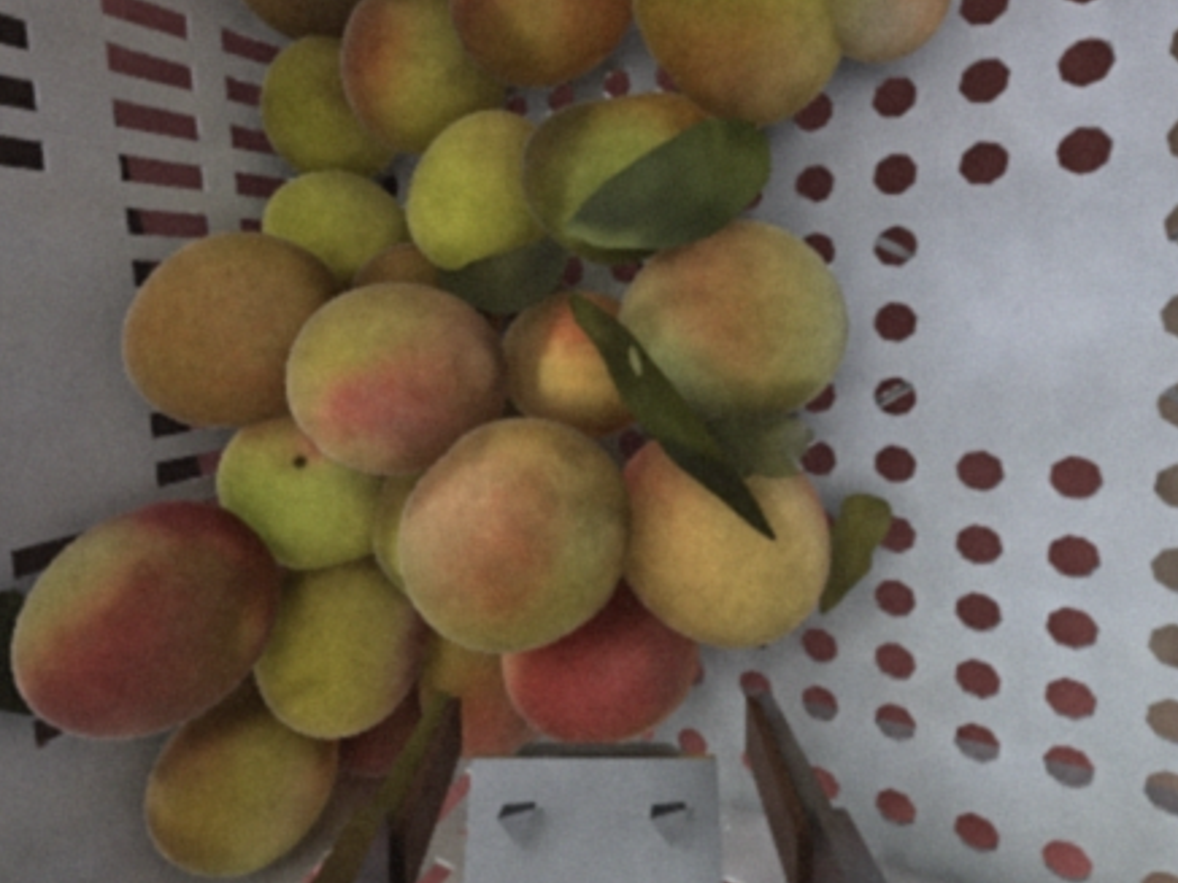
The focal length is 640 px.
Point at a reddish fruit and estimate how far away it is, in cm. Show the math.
Pixel: (206, 584)
Edge pixels: (67, 545), (221, 699)
Span in pixels = √((221 − 67)² + (699 − 545)²) = 218 px
Actual span ≈ 5.7 cm
Depth = focal length × actual span ÷ span in pixels = 640 × 5.7 ÷ 218 = 16.7 cm
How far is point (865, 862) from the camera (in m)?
0.108
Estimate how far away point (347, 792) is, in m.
0.230
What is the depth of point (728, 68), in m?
0.153
